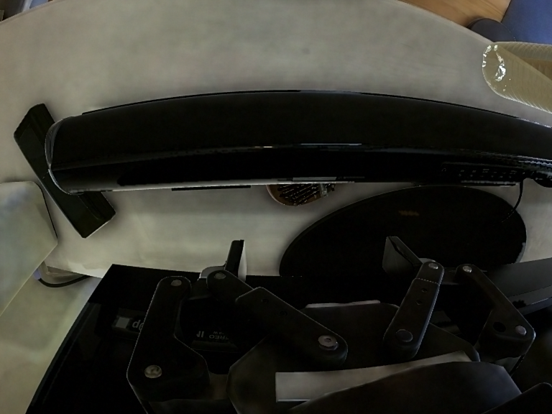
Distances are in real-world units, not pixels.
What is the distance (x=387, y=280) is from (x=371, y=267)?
48 mm

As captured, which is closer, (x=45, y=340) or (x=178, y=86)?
(x=178, y=86)

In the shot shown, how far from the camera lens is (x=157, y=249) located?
29.8 centimetres

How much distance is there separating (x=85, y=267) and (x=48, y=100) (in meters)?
0.226

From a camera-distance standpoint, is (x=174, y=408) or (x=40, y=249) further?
(x=40, y=249)

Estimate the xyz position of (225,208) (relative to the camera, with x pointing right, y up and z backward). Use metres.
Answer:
(-0.052, -0.001, -0.276)

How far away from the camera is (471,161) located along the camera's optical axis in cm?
16.7

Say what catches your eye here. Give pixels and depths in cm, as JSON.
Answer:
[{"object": "black soundbar", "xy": [193, 146], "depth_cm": 16.1}, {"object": "black remote control", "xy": [97, 210], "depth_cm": 24.6}]

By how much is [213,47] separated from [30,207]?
274 millimetres

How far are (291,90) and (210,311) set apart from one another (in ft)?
0.543

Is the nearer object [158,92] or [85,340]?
[85,340]

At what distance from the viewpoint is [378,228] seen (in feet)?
0.930

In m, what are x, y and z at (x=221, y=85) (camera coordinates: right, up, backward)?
(-0.048, 0.106, -0.220)

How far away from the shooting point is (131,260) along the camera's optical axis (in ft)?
1.004

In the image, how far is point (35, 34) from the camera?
17.1 centimetres

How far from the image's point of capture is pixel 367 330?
8.2 cm

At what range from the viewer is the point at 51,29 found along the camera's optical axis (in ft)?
0.565

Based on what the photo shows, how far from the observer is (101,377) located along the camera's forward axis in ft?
0.486
